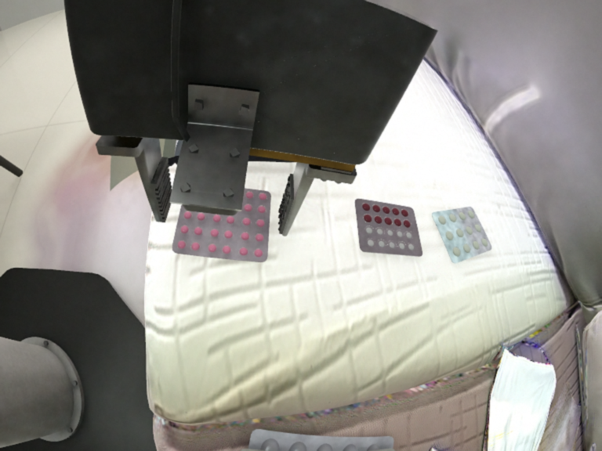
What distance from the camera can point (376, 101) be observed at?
99mm

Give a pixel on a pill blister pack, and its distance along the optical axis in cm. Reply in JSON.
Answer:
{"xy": [381, 225], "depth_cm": 23.3}

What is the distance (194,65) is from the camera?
8.3 cm

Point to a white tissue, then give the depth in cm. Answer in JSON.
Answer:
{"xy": [524, 405], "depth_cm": 16.0}

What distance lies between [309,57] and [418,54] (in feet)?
0.135

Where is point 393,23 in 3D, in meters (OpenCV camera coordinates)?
(0.031, -0.068, 0.072)

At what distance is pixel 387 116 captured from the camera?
106 millimetres

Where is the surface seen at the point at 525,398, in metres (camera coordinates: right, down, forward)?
(0.216, 0.166, 0.163)

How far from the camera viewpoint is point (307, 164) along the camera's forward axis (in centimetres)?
13.6

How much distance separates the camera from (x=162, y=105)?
0.310ft

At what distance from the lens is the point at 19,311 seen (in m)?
0.343

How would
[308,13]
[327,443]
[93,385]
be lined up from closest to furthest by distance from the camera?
[308,13], [327,443], [93,385]

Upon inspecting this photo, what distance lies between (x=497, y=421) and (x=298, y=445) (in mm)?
184

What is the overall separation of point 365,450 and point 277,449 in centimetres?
6.0

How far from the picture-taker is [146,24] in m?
0.066

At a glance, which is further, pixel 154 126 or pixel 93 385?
pixel 93 385

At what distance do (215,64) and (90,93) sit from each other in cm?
5.8

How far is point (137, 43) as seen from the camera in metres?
0.071

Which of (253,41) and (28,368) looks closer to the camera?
(253,41)
